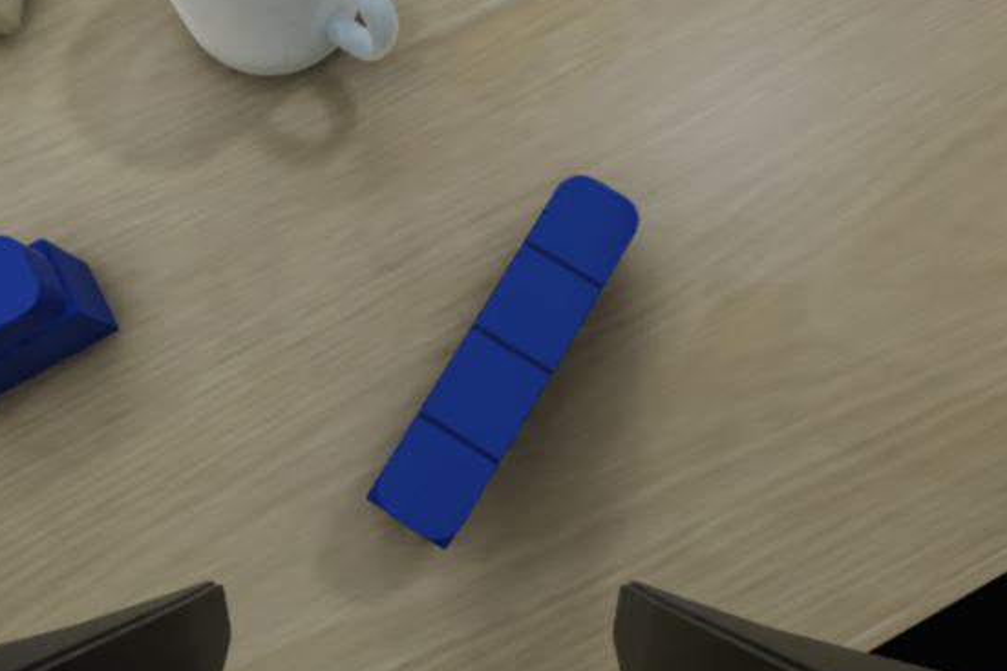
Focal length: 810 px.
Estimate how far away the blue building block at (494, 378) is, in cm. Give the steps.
Actual size ≈ 12.3 cm
Endpoints: (405, 524), (612, 189)
Apparent size = √((612 - 405)² + (524 - 189)²) = 394 px
Distance from the camera = focal length · actual size / apparent size = 810 · 12.3 / 394 = 25.3 cm
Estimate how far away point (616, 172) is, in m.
0.325
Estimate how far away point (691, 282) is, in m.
0.316
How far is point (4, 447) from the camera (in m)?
0.302
